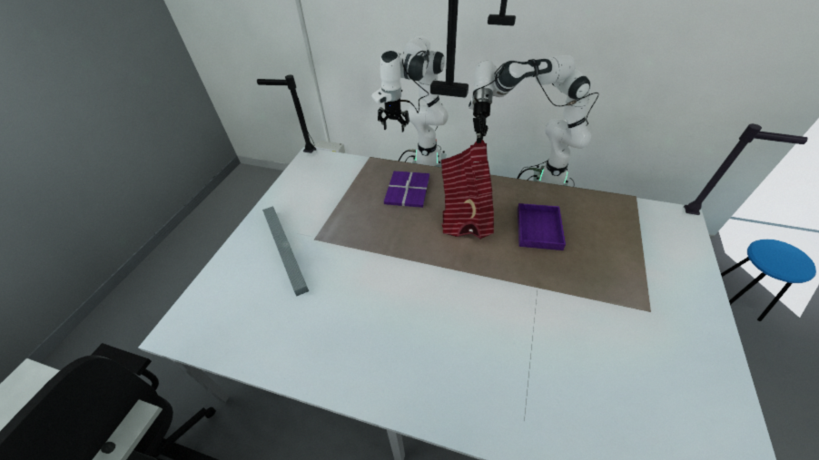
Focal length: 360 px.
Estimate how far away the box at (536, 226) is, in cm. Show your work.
Actual size: about 22.6 cm
Endpoints: (517, 225), (562, 228)
Size in pixels = sqrt((562 - 517)^2 + (228 - 225)^2) = 45 px
Depth = focal length * actual size / size in pixels = 360 * 22.6 / 45 = 180.8 cm
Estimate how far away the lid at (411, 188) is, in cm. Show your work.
Actual size: about 22.5 cm
Endpoints: (388, 187), (426, 190)
Size in pixels = sqrt((426 - 388)^2 + (190 - 187)^2) = 38 px
Depth = focal length * actual size / size in pixels = 360 * 22.5 / 38 = 213.2 cm
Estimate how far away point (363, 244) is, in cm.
184.5
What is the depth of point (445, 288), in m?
1.65
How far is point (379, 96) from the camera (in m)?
1.58
